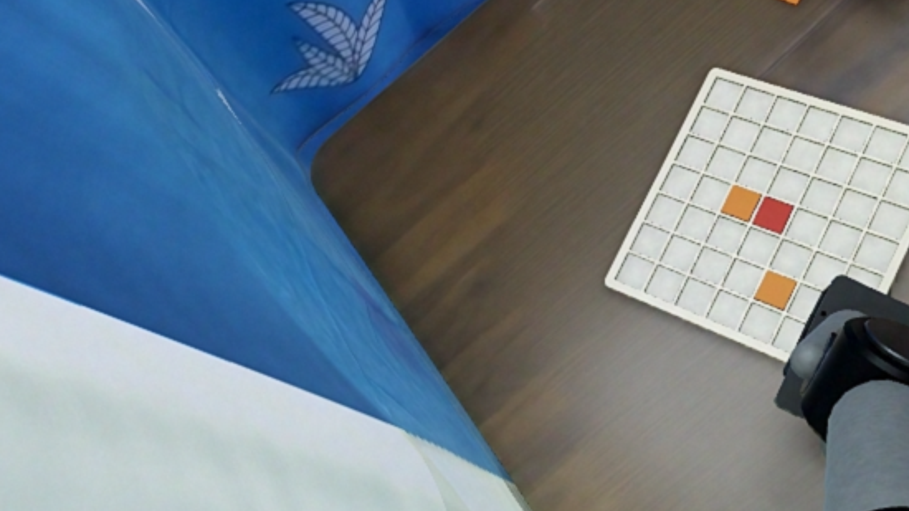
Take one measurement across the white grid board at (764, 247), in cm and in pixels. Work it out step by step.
Physical span ≈ 22.0 cm
Endpoints: (723, 337), (832, 102)
Span in pixels = sqrt((832 - 723)^2 + (337 - 102)^2) = 259 px
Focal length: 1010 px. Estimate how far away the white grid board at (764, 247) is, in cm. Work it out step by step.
Depth = focal length * physical span / span in pixels = 1010 * 22.0 / 259 = 85.8 cm
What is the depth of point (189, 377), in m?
0.443
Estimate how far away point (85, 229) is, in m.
0.462
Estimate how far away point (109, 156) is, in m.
0.529
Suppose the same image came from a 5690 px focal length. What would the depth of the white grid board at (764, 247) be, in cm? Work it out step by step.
Depth = focal length * physical span / span in pixels = 5690 * 22.0 / 259 = 483.3 cm
